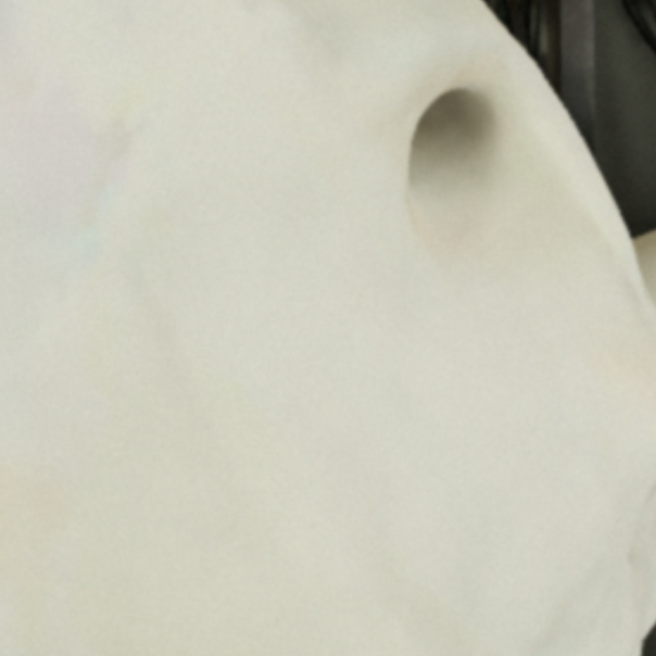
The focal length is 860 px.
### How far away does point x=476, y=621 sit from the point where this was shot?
Point x=476, y=621 sits about 7.8 in away.

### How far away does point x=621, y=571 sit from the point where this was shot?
Point x=621, y=571 sits about 9.0 in away.

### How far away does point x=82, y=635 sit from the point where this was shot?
Point x=82, y=635 sits about 6.7 in away.

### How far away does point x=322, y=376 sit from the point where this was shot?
Point x=322, y=376 sits about 7.6 in away.

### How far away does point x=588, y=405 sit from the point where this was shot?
Point x=588, y=405 sits about 8.3 in away.

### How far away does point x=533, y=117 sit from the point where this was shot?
Point x=533, y=117 sits about 9.2 in away.

